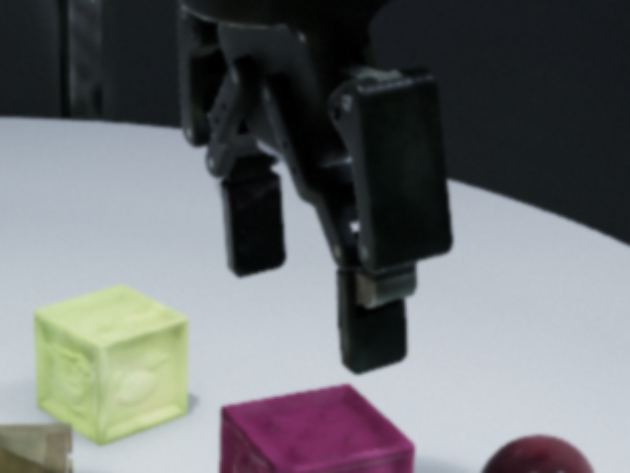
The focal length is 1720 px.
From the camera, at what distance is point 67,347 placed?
0.831m

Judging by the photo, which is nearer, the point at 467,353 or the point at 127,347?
the point at 127,347

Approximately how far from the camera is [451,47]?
1.520m

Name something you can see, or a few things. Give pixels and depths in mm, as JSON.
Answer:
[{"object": "lime green block", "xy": [129, 383], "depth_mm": 828}]

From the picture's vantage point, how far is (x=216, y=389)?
88.7 centimetres

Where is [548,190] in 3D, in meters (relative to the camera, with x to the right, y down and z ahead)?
(0.216, -0.043, 1.594)

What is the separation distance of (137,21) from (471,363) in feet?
2.052

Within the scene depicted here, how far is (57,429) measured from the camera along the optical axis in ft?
2.388

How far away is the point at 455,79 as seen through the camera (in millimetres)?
1533

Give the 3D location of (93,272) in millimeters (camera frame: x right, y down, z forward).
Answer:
(-131, 21, 1024)

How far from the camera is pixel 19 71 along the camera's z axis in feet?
4.693

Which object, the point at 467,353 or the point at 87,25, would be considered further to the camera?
the point at 87,25

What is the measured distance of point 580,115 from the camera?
1573 millimetres

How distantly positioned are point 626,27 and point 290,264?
0.619 m

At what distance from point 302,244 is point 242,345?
15.4 cm

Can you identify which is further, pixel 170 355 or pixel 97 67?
pixel 97 67

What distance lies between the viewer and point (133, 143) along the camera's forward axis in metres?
1.249

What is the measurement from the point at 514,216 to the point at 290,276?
0.612ft
